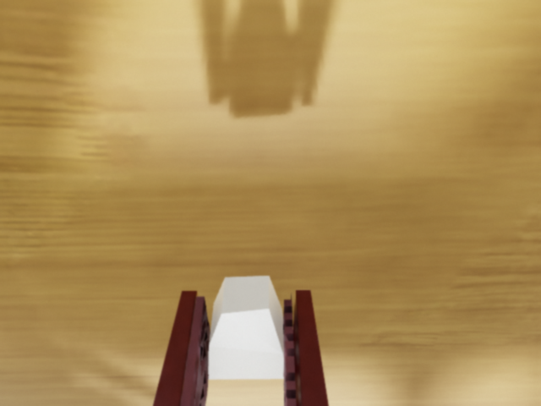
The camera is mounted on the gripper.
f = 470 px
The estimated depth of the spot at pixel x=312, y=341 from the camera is 11.0 centimetres.
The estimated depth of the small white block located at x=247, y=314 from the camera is 11.1 centimetres.
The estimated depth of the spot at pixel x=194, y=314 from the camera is 11.6 centimetres.
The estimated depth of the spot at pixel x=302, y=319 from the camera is 11.4 centimetres.
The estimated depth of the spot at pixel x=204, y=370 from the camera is 11.5 centimetres.
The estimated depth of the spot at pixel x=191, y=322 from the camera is 11.4 centimetres.
